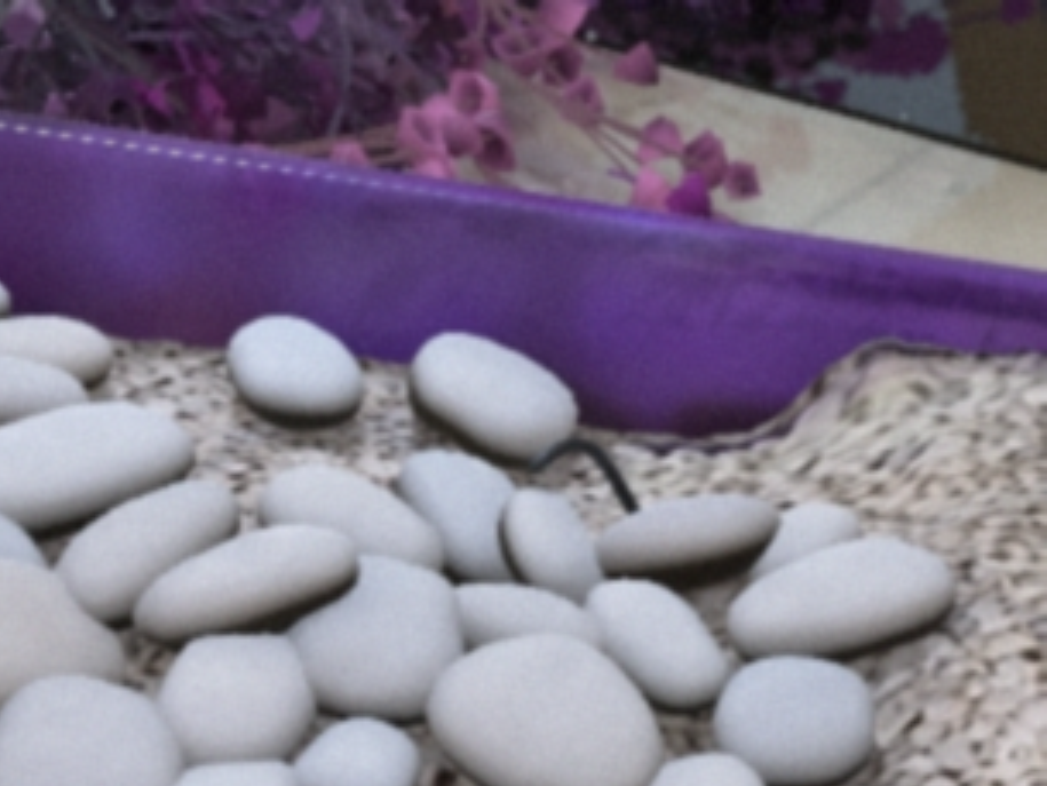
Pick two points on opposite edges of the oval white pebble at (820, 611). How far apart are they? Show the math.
Real span ≈ 3.2 cm
Edge pixels: (731, 641), (946, 569)
Span in pixels = √((946 - 731)² + (641 - 569)²) = 227 px
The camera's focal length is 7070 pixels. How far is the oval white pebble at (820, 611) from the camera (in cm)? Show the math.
Distance from the camera = focal length · real span / span in pixels = 7070 · 3.2 / 227 = 99.7 cm
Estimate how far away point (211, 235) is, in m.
1.081
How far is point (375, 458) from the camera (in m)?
1.051
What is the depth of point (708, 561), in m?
0.994
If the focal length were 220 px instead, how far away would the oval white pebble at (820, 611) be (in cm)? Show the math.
Distance from the camera = focal length · real span / span in pixels = 220 · 3.2 / 227 = 3.1 cm
